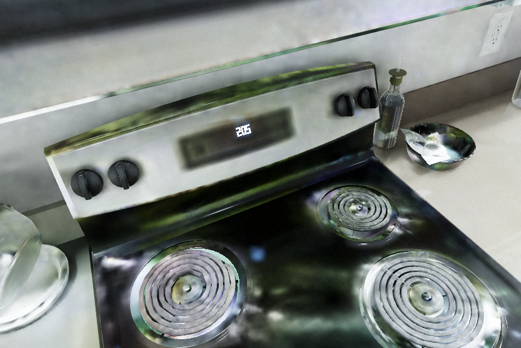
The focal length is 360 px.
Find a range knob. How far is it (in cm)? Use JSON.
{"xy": [365, 97], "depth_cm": 86.7}
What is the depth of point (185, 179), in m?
0.76
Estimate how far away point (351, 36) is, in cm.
40.7
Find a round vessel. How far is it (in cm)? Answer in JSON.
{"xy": [8, 234], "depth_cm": 63.4}
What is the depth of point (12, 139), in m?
0.69
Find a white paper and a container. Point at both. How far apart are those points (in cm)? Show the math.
White paper: pixel (433, 152), depth ~ 94.1 cm
Container: pixel (389, 131), depth ~ 100.5 cm
Difference across the image ~ 11.0 cm
Depth difference = 100.5 - 94.1 = 6.4 cm
Total distance = sqrt(difference across the image**2 + depth difference**2) = sqrt(11.0**2 + 6.4**2) = 12.7 cm
